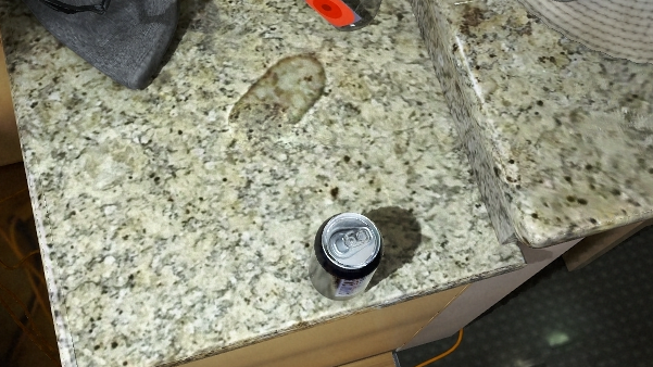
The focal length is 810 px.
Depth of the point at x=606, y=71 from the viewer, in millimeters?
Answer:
836 millimeters
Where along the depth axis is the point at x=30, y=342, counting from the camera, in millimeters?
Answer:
1642 millimeters
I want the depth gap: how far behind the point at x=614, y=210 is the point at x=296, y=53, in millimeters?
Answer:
163 millimeters
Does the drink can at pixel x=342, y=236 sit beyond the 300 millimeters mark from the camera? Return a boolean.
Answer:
true
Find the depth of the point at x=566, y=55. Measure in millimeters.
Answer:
839 millimeters
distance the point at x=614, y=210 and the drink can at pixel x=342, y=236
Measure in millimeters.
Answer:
265 millimeters
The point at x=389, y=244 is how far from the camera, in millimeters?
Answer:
877 millimeters
